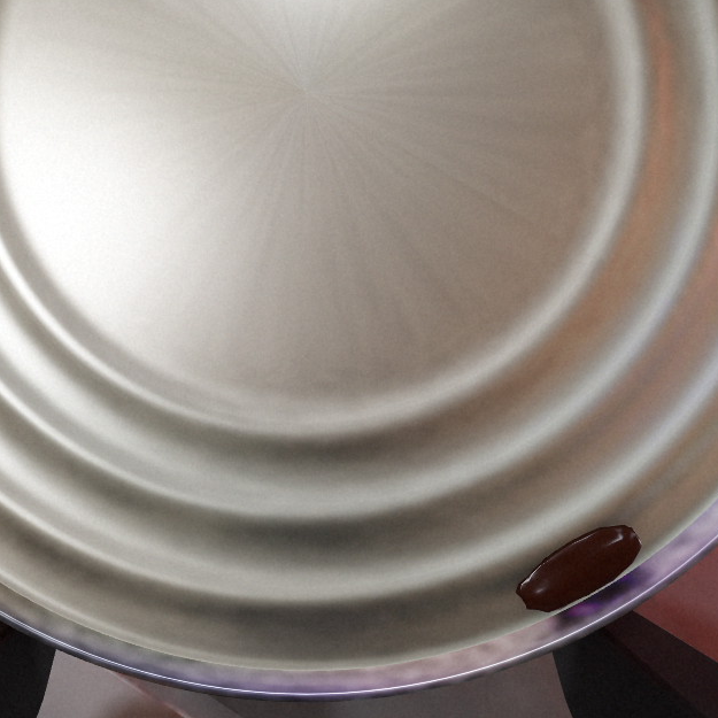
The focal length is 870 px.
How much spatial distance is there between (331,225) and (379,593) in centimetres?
4.8

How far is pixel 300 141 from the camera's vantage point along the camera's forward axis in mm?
113

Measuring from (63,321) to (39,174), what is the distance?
2.0 cm

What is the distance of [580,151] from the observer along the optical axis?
0.12m

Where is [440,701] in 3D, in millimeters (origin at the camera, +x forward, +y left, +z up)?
(220, -20, -86)

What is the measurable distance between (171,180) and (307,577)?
54mm

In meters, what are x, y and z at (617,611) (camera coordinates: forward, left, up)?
(0.110, -0.032, -0.031)

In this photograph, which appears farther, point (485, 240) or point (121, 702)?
point (121, 702)

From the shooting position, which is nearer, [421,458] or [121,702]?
[421,458]

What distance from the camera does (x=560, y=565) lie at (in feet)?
0.37

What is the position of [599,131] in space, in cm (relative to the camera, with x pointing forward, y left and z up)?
(11.6, -3.1, 3.0)

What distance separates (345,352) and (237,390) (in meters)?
0.01

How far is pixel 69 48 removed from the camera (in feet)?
0.37

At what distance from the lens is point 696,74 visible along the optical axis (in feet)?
0.39

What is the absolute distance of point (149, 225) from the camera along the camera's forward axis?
0.11 metres

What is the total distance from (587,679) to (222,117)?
95 millimetres

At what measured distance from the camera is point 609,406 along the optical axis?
0.12 m

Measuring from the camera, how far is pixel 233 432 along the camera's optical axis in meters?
0.11

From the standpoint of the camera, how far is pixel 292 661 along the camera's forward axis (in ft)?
0.36
